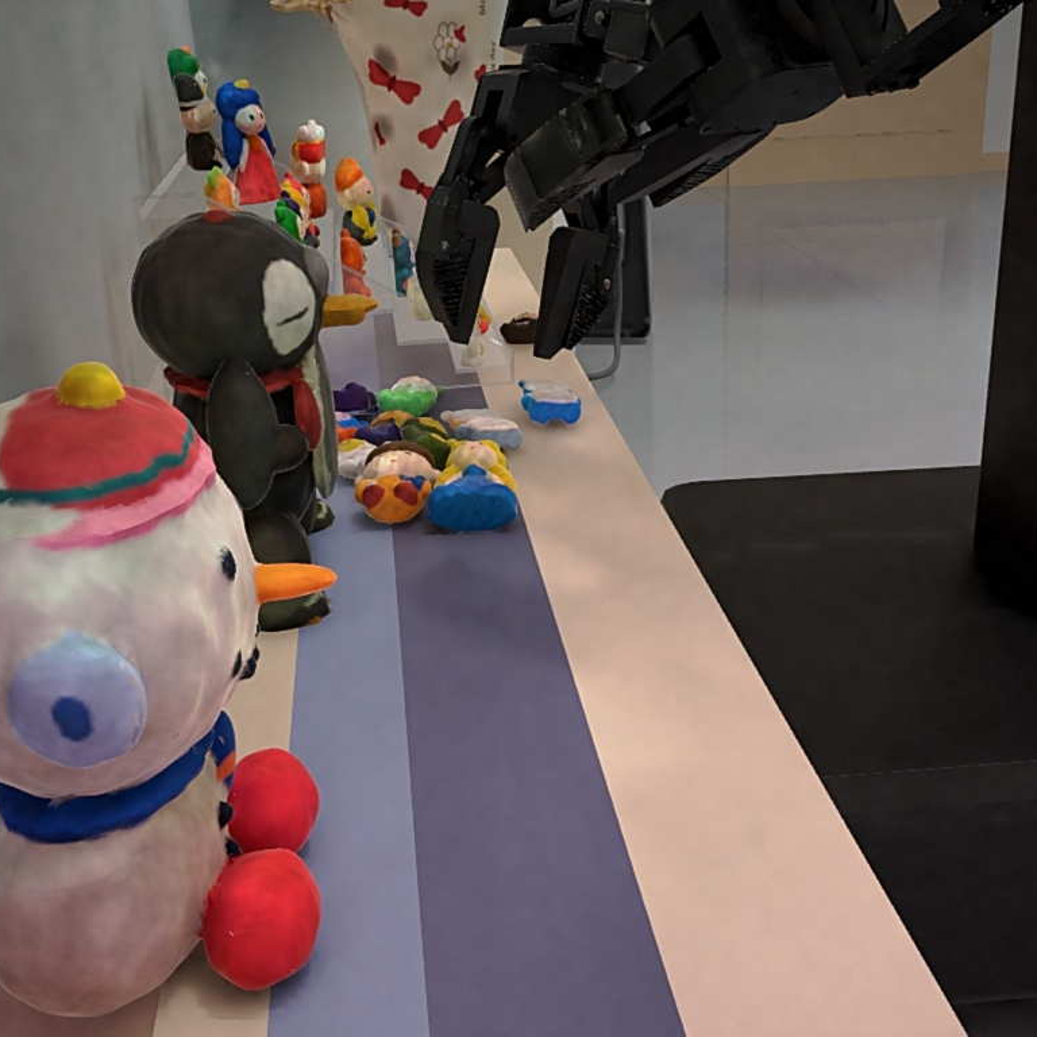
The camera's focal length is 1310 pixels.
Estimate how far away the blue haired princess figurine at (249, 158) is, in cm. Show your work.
Physical size ≈ 9.8 cm
Endpoints: (235, 81), (258, 203)
Size in the image = sqrt((258 - 235)^2 + (203 - 81)^2) = 124 px
Depth = focal length * physical size / size in the image = 1310 * 9.8 / 124 = 103.5 cm
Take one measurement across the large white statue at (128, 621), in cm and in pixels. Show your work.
Physical size ≈ 18.2 cm
Endpoints: (128, 386), (128, 1003)
Size in the image = 1003 - 386 = 617 px
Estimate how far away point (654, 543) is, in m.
0.717
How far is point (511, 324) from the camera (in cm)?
108.5
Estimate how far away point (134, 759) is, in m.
0.366
